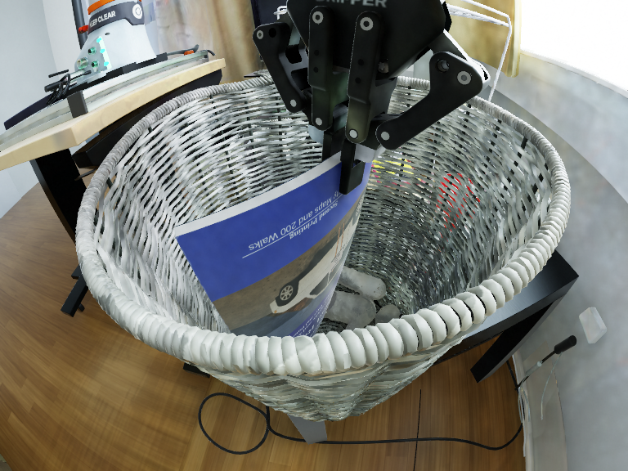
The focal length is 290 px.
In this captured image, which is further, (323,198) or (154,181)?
(154,181)

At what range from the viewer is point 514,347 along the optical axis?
0.513m

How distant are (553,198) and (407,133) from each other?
7.0 cm

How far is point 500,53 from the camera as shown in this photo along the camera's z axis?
22.87 inches

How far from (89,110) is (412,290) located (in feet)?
1.691

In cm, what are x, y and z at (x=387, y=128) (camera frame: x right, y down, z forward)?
(3.4, -5.0, 12.5)

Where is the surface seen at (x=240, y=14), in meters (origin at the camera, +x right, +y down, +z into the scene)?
(-0.472, -1.426, 1.424)

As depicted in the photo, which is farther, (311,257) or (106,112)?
(106,112)

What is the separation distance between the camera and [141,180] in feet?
0.583

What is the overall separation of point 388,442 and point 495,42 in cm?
111.4

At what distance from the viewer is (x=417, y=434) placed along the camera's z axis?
0.580 metres

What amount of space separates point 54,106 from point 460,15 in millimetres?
791

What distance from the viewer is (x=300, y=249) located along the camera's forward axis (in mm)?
174

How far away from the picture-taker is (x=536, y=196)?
0.122 m

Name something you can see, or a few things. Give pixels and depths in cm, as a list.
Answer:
- black power cable (258,410): 65.4 cm
- grey wicker basket (284,370): 5.4 cm
- white wire shelf (461,10): 29.2 cm

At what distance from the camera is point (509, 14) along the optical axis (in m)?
0.486

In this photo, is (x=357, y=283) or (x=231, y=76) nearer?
(x=357, y=283)

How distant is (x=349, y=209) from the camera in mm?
205
